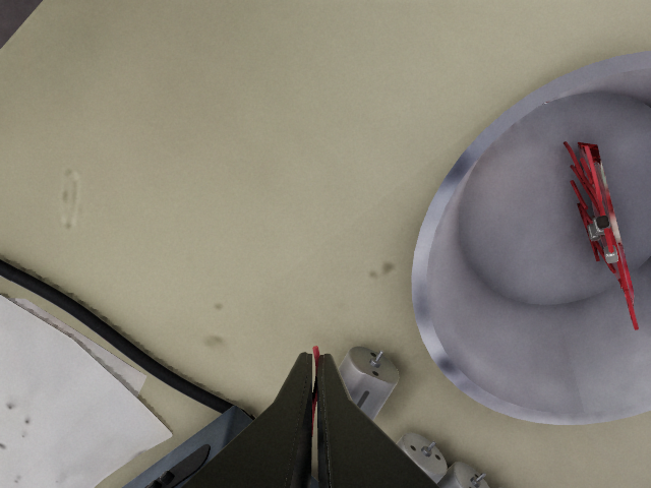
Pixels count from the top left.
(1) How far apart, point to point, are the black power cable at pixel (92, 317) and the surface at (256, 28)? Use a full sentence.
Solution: Going straight from the black power cable at pixel (92, 317) to the surface at (256, 28) covers 13.7 centimetres.
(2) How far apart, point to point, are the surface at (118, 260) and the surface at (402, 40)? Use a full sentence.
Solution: Going straight from the surface at (118, 260) to the surface at (402, 40) covers 14.3 centimetres.
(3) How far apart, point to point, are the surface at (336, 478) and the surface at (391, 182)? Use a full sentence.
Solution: Going straight from the surface at (336, 478) to the surface at (391, 182) covers 17.3 centimetres.
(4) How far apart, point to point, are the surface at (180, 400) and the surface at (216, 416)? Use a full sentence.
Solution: Going straight from the surface at (180, 400) to the surface at (216, 416) covers 1.8 centimetres.
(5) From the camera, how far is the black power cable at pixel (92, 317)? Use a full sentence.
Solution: The depth of the black power cable at pixel (92, 317) is 29.3 centimetres.
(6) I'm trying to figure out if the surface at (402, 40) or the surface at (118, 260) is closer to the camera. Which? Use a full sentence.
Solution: Between the surface at (402, 40) and the surface at (118, 260), the one that comes first in depth is the surface at (402, 40).
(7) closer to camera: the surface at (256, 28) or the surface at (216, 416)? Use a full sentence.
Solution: Comparing how far the surface at (256, 28) and the surface at (216, 416) are from the camera, the nearer is the surface at (256, 28).
